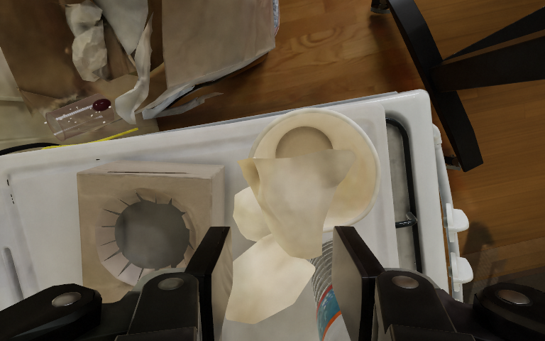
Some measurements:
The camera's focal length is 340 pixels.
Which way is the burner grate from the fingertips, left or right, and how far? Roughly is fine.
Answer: Right by 6 inches.
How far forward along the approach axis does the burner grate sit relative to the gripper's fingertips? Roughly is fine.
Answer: 10 inches.
